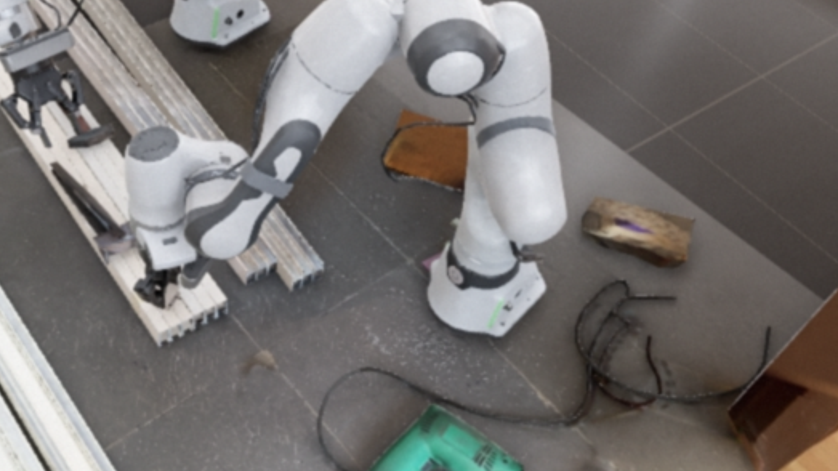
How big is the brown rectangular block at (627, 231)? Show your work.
True size ≈ 20.8 cm
Endpoints: (581, 221), (688, 245)
Apparent size = sqrt((688 - 581)^2 + (245 - 221)^2) = 110 px
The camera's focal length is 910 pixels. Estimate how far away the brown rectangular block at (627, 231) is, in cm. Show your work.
Depth = focal length * true size / apparent size = 910 * 20.8 / 110 = 172.1 cm
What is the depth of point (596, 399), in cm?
156.9
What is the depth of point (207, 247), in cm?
123.1
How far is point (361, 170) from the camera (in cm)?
185.0
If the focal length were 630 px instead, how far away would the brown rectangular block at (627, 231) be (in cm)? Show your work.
Depth = focal length * true size / apparent size = 630 * 20.8 / 110 = 119.1 cm
